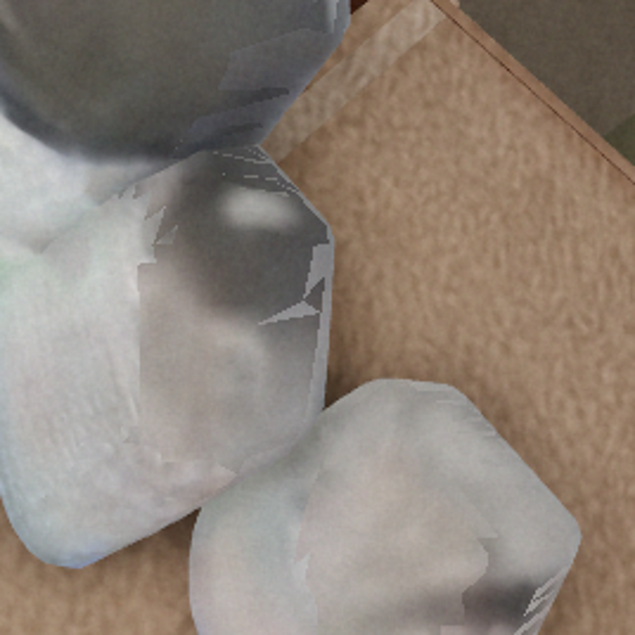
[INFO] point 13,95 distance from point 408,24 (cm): 10.0
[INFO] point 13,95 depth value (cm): 18.1
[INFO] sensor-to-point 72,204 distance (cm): 19.4
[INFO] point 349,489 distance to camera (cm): 20.6
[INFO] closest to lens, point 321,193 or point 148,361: point 148,361
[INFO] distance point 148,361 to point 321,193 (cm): 6.4
